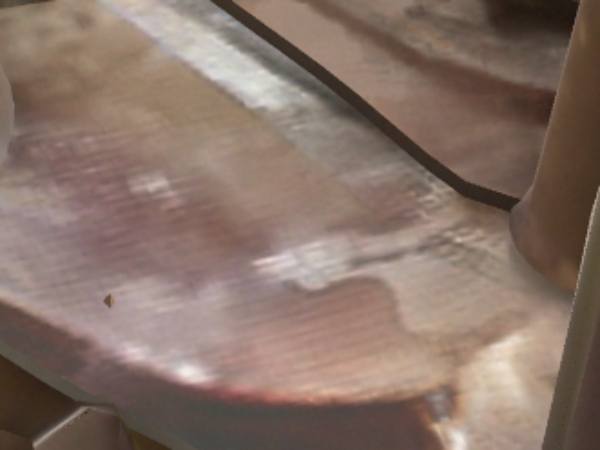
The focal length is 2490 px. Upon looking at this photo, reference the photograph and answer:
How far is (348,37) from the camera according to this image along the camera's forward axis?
0.421m

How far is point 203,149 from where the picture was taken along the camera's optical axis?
410mm

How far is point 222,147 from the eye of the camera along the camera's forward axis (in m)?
0.411

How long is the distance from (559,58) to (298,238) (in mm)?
57

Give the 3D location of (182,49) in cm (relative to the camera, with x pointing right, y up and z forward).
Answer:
(-2.0, 3.0, 42.5)

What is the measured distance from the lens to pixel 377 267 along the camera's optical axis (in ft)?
1.296

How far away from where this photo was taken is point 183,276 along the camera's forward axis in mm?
393

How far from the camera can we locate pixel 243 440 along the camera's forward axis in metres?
0.374

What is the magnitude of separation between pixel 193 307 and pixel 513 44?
76mm

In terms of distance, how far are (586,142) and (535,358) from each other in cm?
3.5

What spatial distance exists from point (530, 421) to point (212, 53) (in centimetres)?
9.1

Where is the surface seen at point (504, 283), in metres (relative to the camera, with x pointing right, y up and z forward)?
(0.032, -0.009, 0.393)

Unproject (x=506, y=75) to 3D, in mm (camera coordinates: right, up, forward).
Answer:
(35, 25, 416)

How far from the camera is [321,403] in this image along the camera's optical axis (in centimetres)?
37.8

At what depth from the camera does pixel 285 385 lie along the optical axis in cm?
38.0

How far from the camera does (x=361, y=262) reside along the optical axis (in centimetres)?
39.6

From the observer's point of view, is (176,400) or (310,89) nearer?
(176,400)

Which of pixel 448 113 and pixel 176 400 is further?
pixel 448 113

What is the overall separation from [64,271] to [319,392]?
0.151 feet

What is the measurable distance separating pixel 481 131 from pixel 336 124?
0.025 metres

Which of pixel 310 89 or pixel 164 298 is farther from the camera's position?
pixel 310 89
